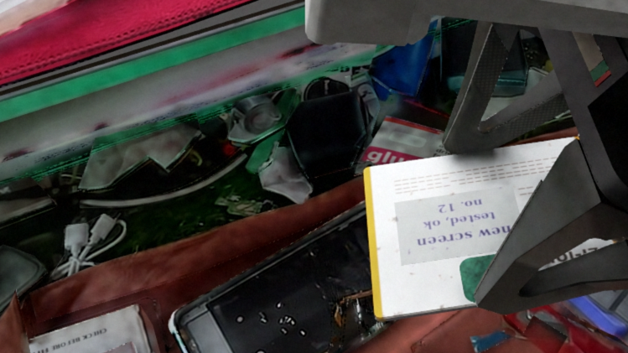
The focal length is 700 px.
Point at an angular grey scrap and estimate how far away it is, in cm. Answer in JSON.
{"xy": [100, 168], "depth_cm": 50.6}
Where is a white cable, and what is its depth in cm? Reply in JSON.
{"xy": [81, 236], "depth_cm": 48.4}
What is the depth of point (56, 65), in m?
0.309
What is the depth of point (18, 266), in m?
0.463
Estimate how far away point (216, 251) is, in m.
0.474
